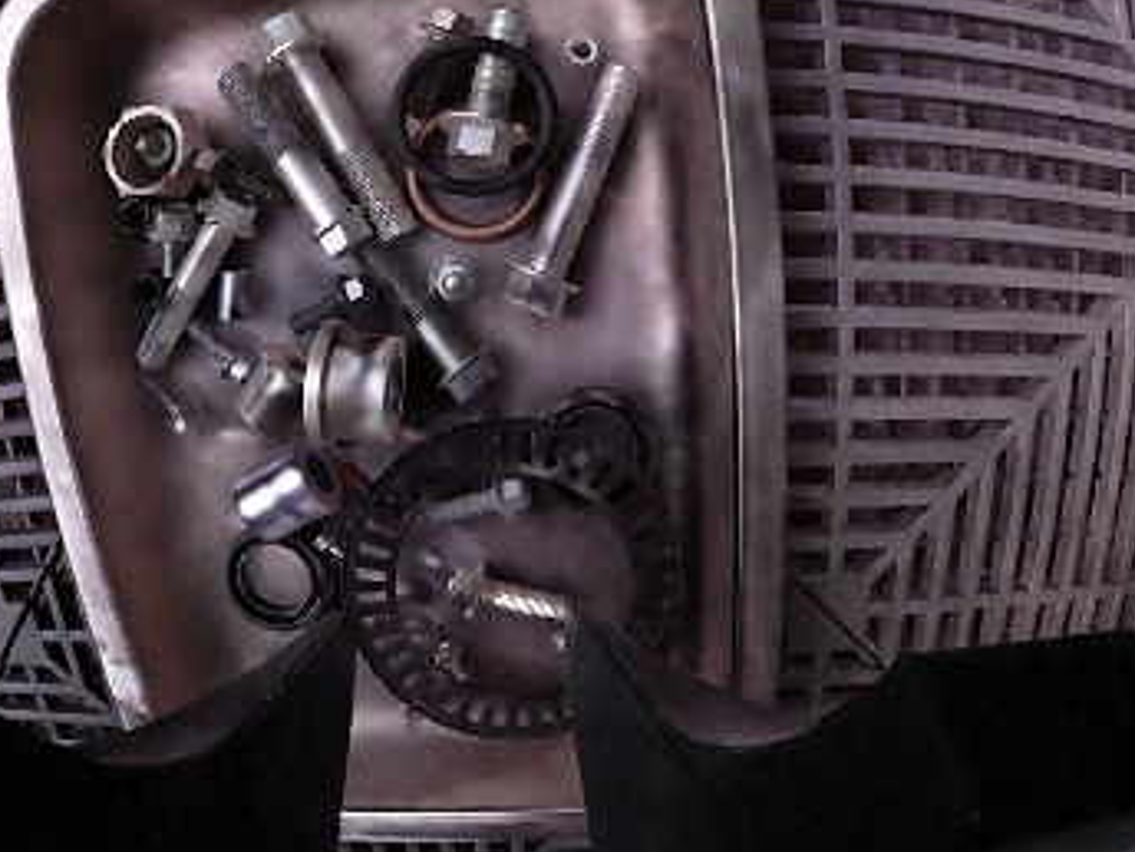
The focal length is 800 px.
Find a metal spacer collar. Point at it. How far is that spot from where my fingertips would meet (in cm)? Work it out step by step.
Where the fingertips would meet: at (454, 598), depth ≈ 14.4 cm
Metal spacer collar: at (371, 384), depth ≈ 18.2 cm
Ahead = object depth - fingertip depth = 18.2 - 14.4 = 3.8 cm
Right of the fingertips ≈ -2.0 cm
Down from the fingertips ≈ -4.6 cm
Straight-line distance = √(ahead² + right² + down²) = √(3.8² + (-2.0)² + (-4.6)²) = 6.3 cm
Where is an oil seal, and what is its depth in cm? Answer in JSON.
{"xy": [608, 397], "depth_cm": 19.9}
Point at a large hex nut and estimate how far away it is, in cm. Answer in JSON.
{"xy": [133, 117], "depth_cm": 17.4}
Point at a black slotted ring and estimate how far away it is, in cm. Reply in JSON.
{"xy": [351, 549], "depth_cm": 21.6}
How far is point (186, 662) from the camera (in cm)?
24.0
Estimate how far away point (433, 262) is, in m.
0.198
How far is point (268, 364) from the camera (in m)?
0.191
